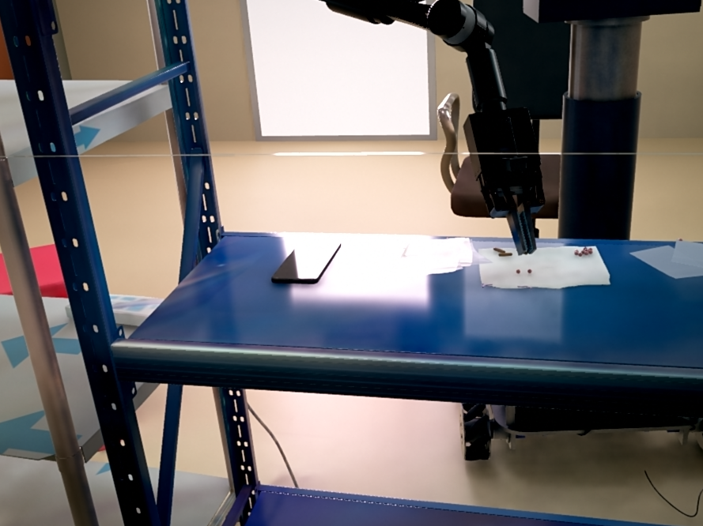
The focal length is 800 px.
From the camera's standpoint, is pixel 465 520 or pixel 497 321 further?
pixel 465 520

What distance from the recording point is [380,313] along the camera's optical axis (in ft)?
3.541

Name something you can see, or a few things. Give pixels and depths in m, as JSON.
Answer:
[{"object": "black phone", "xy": [304, 259], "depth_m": 1.249}]

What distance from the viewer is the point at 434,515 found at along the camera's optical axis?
1513 mm

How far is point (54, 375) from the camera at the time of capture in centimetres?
112.1

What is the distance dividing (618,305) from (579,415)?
85.4 centimetres

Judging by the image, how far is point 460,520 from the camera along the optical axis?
4.903ft

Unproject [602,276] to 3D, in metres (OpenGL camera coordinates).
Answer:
(0.355, -0.019, -1.135)

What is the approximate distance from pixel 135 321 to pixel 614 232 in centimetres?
101.4

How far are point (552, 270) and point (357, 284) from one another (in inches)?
11.19

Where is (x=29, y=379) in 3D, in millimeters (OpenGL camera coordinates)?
(-557, -202, -1382)

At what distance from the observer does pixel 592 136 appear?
1.648 meters

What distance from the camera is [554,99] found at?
2.671m

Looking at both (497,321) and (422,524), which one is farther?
(422,524)

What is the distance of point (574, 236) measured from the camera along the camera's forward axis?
175.4 centimetres

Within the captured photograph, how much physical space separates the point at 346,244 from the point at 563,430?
2.593 feet

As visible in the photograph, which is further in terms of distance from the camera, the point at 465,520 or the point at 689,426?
the point at 689,426

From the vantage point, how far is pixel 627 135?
1.648 meters
